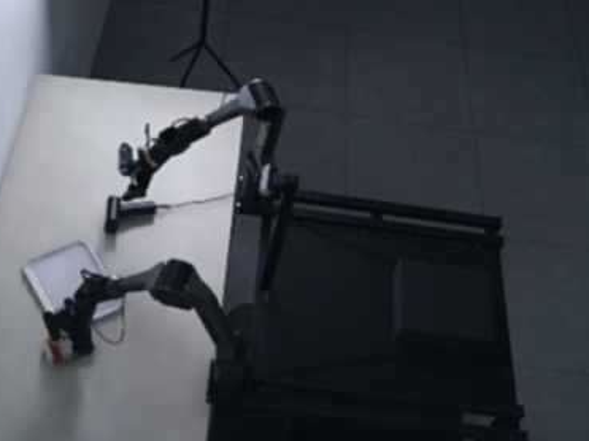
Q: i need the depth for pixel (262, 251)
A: Approx. 2.43m.
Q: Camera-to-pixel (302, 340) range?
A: Approx. 2.27m.
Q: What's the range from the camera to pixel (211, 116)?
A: Approx. 2.12m.
